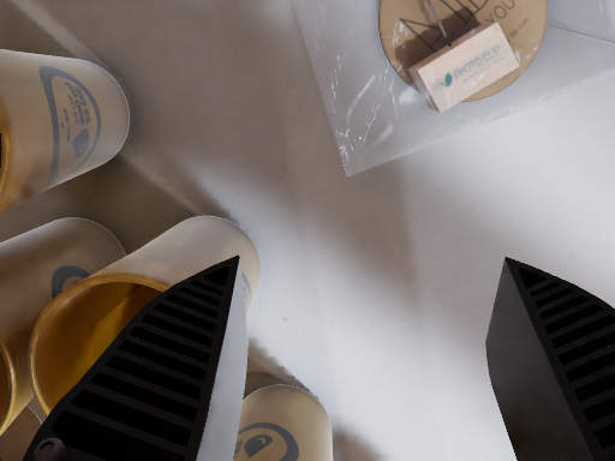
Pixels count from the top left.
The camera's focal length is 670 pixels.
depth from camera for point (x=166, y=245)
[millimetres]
Approximately 268 millimetres.
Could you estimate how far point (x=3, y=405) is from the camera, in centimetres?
Approximately 26.2 centimetres.
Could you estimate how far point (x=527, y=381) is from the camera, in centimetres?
It's roughly 11.2 centimetres from the lens.
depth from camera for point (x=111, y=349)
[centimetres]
Looks like 10.5 centimetres.
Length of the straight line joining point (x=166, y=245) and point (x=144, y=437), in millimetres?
Roughly 181 millimetres.
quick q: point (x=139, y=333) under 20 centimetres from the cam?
Yes.
